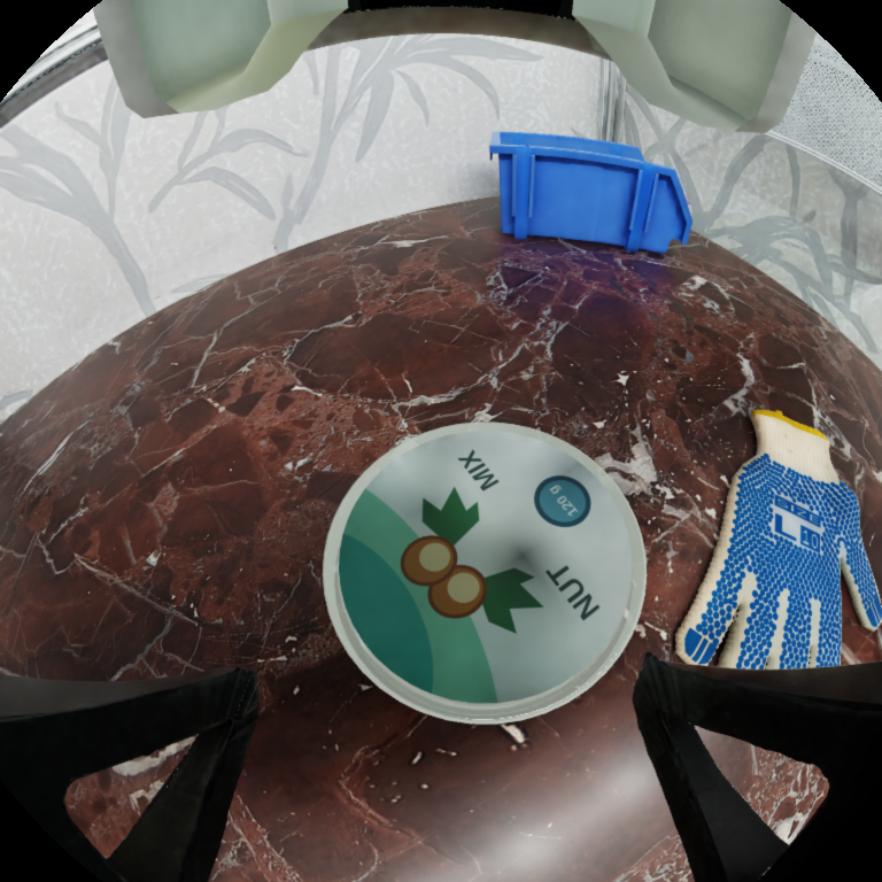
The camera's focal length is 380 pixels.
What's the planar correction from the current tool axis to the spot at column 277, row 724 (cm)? 7.5 cm to the left, then 6.7 cm down.
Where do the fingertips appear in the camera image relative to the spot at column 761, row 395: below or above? Below.
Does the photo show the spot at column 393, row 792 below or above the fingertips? Below.
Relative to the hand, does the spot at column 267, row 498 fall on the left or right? Left.
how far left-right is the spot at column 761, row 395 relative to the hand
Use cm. 25.4 cm to the right.
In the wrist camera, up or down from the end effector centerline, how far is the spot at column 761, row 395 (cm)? 9.6 cm up.
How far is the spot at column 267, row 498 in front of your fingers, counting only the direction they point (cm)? Approx. 13.2 cm.
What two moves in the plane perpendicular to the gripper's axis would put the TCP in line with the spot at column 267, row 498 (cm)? 10.1 cm to the left, then 2.7 cm up.
